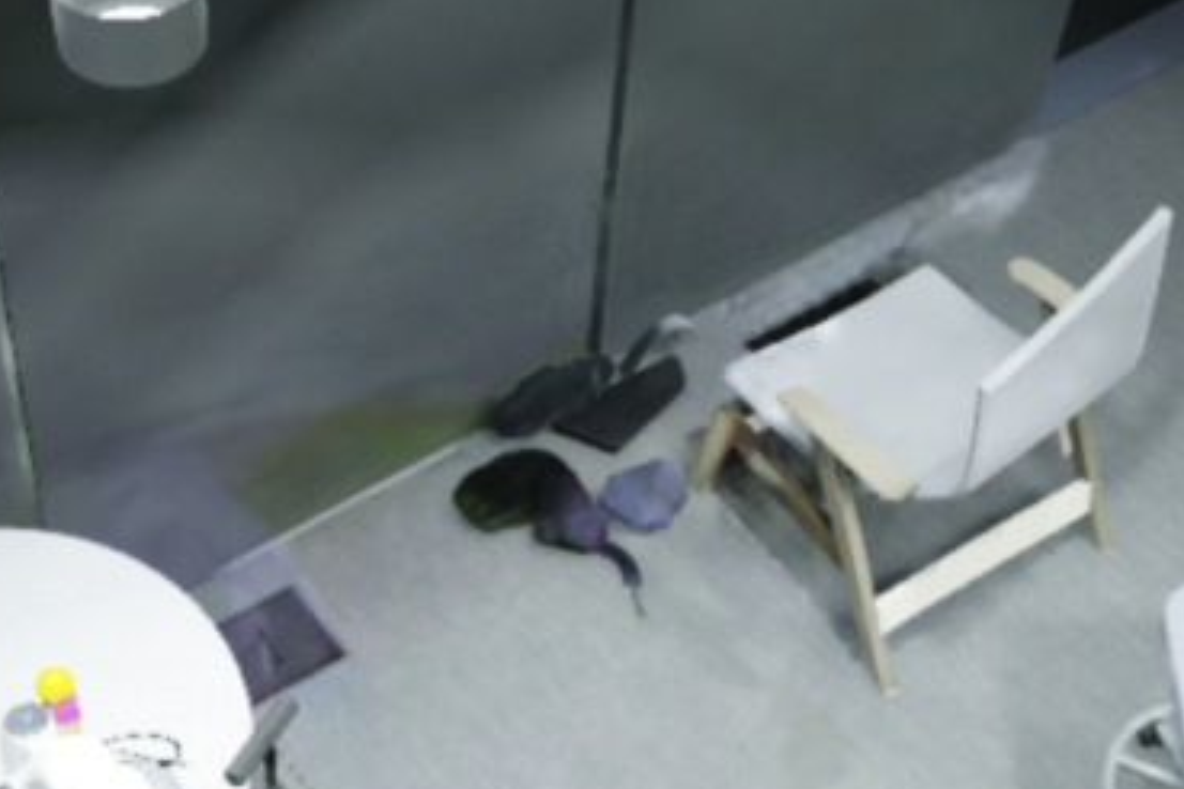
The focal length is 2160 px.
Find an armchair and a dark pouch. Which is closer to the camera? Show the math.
Armchair: pixel (855, 444), depth ≈ 448.6 cm
Dark pouch: pixel (514, 505), depth ≈ 497.3 cm
Comparison: 448.6 < 497.3
Closer to the camera: armchair
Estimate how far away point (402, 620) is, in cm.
483.1
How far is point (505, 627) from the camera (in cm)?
482.0
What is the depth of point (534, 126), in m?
4.598
